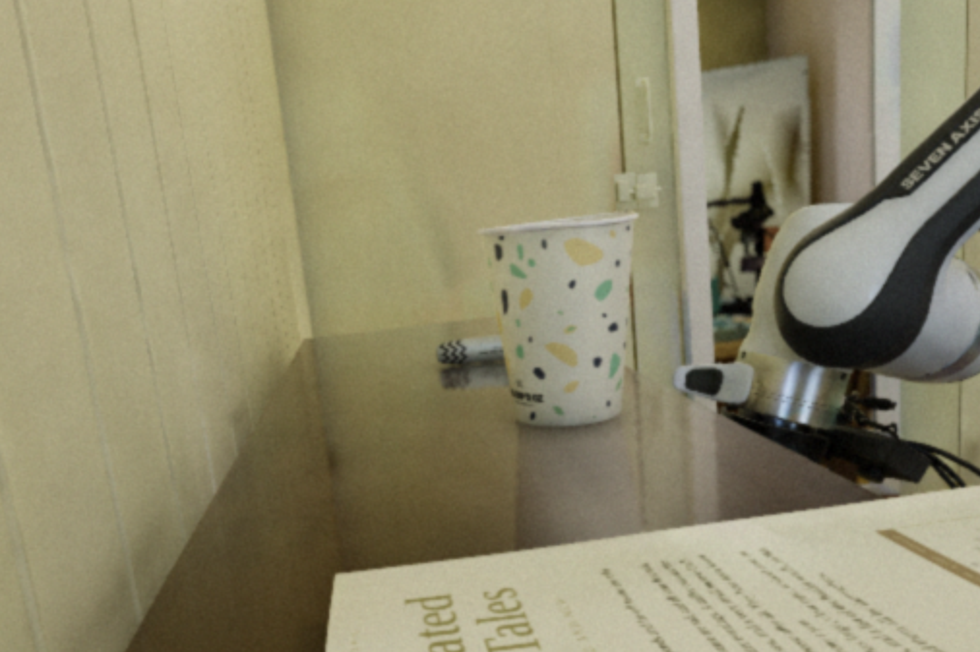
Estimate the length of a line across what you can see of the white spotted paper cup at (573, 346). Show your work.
True span ≈ 11.2 cm
Opposite edges: (557, 219), (584, 423)
Span in pixels = sqrt((584 - 557)^2 + (423 - 219)^2) = 206 px
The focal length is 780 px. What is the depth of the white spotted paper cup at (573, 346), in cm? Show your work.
Depth = focal length * true span / span in pixels = 780 * 11.2 / 206 = 42.4 cm
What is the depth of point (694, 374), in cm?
67.5
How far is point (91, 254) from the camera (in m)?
0.321
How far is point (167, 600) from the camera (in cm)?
27.0
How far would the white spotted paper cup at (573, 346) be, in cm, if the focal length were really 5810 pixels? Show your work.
Depth = focal length * true span / span in pixels = 5810 * 11.2 / 206 = 315.9 cm
